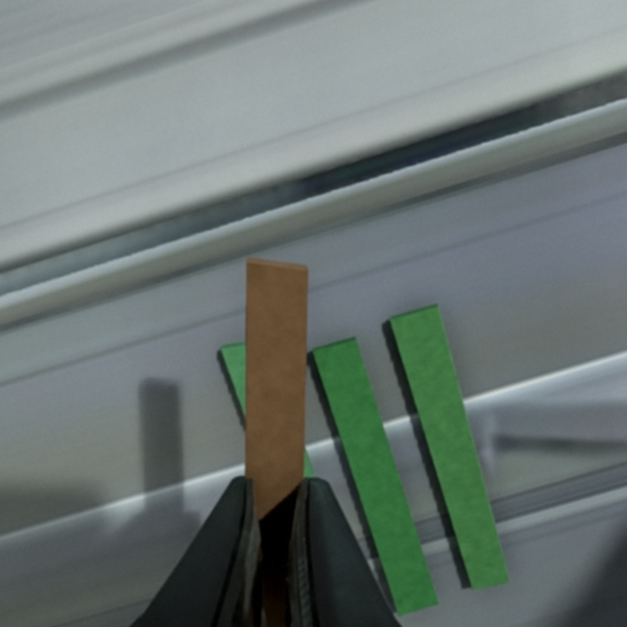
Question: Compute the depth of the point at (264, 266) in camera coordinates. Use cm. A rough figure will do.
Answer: 8 cm.

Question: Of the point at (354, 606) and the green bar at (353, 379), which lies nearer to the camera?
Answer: The point at (354, 606).

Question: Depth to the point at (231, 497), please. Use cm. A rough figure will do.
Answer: 9 cm.

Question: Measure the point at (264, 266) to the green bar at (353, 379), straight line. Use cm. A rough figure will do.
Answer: 7 cm.

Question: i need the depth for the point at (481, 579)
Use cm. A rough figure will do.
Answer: 16 cm.

